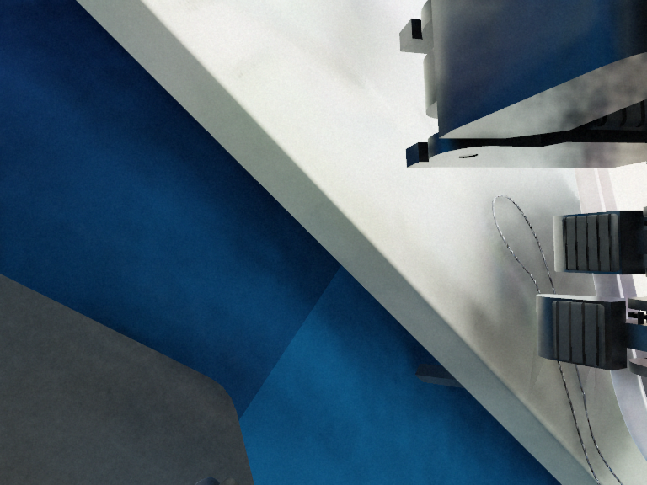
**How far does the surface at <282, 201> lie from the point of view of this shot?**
18.8 cm

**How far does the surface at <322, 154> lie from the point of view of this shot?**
16.7 cm

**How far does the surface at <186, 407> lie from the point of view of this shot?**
40.0 cm

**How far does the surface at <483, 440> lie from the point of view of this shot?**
120.6 cm

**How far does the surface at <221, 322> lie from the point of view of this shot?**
83.6 cm

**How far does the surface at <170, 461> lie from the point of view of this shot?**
38.2 cm

